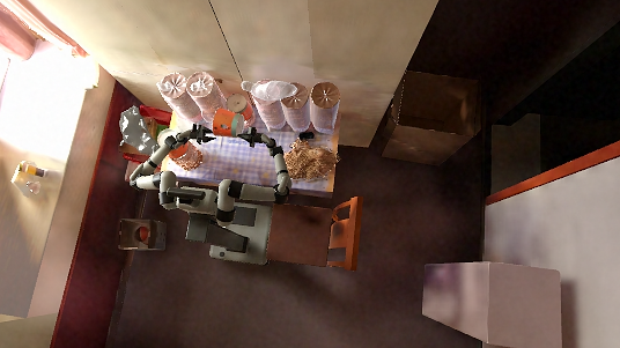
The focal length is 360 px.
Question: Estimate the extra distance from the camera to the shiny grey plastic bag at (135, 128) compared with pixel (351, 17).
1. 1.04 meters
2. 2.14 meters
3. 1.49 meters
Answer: 1

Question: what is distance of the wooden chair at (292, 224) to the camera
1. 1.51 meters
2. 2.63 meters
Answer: 2

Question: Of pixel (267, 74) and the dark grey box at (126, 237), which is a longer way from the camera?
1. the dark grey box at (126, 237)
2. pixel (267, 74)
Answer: 1

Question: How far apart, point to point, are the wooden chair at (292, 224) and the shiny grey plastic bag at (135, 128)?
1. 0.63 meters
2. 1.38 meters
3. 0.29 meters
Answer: 2

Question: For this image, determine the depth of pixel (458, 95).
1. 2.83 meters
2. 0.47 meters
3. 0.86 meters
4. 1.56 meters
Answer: 1

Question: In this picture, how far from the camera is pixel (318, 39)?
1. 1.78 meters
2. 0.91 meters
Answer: 1

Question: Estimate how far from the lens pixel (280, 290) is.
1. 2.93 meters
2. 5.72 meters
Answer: 1

